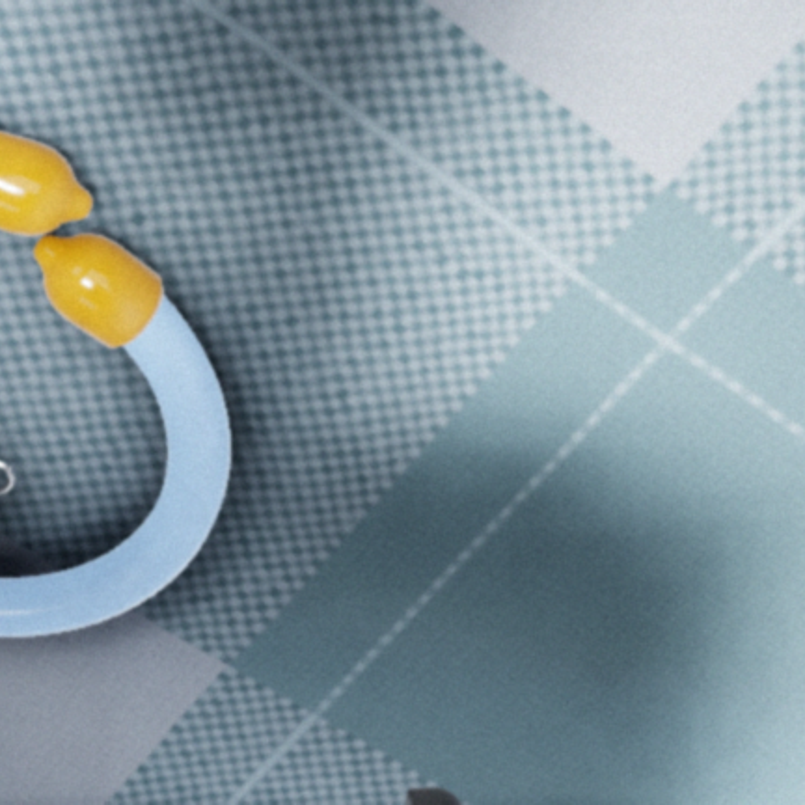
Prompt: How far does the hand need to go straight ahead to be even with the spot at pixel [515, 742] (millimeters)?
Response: 63

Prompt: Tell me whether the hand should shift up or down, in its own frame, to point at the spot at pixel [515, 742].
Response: down

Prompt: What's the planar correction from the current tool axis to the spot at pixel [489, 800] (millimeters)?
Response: 33 right / 51 down

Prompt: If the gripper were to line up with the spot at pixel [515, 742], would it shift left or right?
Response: right

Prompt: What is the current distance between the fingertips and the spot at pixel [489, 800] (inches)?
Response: 3.5

